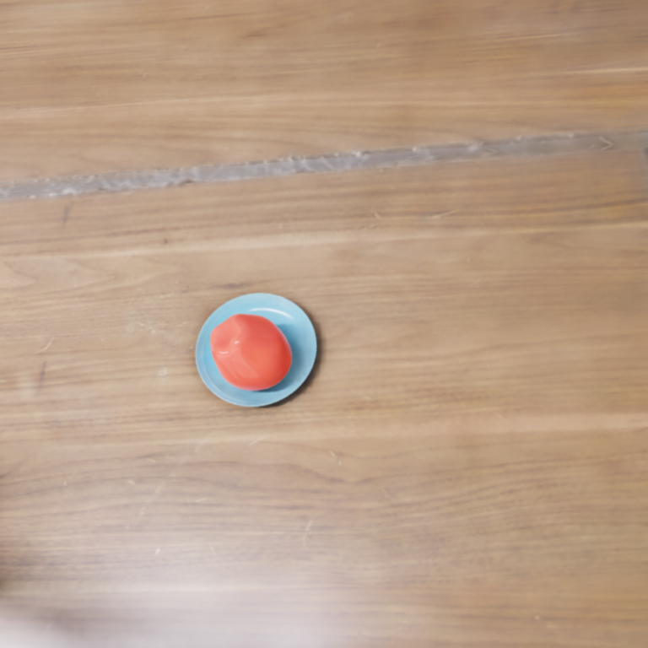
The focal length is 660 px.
please estimate depth for the red apple at (252,348) Answer: About 479 mm.
please estimate depth for the spot at pixel (630,50) Answer: About 645 mm.
please estimate depth for the spot at pixel (485,602) Answer: About 452 mm.
please estimate depth for the spot at pixel (183,78) Answer: About 672 mm.
please estimate depth for the spot at pixel (525,288) Answer: About 548 mm.
please estimate depth for the spot at pixel (175,177) Answer: About 621 mm.
Measure how far the red apple at (252,348) and the spot at pixel (181,369) are from each other. Answer: About 91 mm.
The spot at pixel (525,288) from the spot at pixel (175,177), distance? Answer: About 334 mm.
